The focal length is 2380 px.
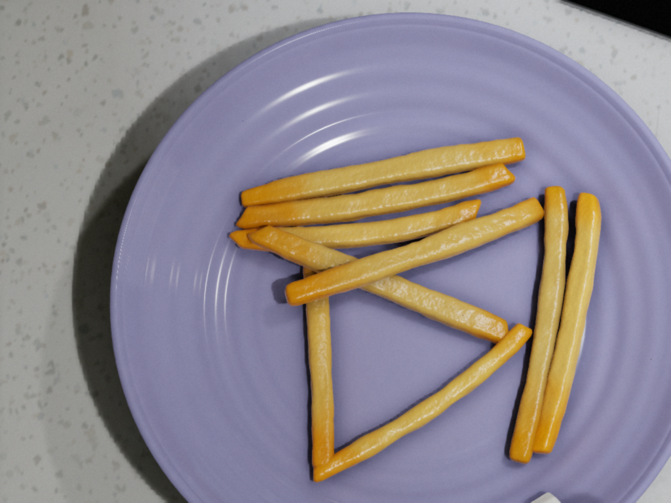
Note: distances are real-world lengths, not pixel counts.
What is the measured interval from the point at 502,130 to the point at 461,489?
0.403 feet

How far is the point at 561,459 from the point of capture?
0.778 meters

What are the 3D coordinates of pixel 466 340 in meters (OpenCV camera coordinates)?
(0.043, 0.030, 0.791)

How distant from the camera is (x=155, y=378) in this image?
77.7 centimetres

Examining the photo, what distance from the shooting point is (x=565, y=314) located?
783mm

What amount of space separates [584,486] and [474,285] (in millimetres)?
77

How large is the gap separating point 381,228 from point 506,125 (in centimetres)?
5.7

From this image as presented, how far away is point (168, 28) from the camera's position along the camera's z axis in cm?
86.3

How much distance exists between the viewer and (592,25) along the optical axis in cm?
86.0

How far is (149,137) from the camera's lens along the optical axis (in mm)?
854

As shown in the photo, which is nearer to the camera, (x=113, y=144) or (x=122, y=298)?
(x=122, y=298)

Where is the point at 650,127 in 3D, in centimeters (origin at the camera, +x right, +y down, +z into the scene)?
(11.3, -4.4, 85.1)

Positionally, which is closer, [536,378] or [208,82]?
[536,378]

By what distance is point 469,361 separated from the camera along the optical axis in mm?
789

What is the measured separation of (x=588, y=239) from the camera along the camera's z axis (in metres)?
0.787

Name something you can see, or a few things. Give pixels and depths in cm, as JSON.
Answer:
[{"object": "yellow french fry", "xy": [487, 155], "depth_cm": 79.7}]

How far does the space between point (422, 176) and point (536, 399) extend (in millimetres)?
84
